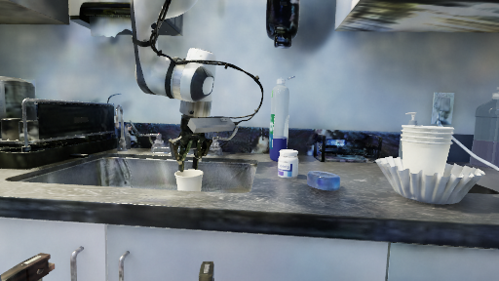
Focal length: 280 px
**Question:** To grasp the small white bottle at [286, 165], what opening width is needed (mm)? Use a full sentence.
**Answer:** A grasp on the small white bottle at [286, 165] requires a jaw opening of about 47 mm.

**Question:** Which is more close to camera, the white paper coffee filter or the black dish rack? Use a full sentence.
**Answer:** Weighing the white paper coffee filter against the black dish rack for camera distance, the nearer is the white paper coffee filter.

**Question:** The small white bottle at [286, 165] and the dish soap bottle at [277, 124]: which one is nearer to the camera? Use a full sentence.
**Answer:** Depth-wise, of the small white bottle at [286, 165] and the dish soap bottle at [277, 124], the nearer is the small white bottle.

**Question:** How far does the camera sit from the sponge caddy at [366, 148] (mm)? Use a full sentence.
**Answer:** In this image, the depth of the sponge caddy at [366, 148] is roughly 896 mm.

